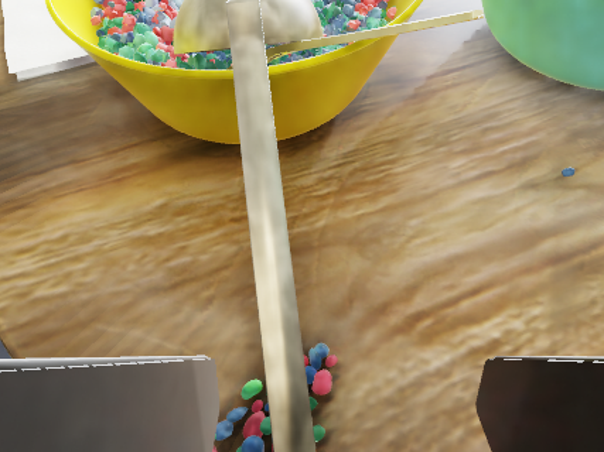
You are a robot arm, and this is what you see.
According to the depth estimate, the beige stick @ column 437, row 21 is 16.5 centimeters from the camera.
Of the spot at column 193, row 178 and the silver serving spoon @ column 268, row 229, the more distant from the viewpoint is the spot at column 193, row 178.
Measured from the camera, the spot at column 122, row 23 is 25.1 centimeters away.
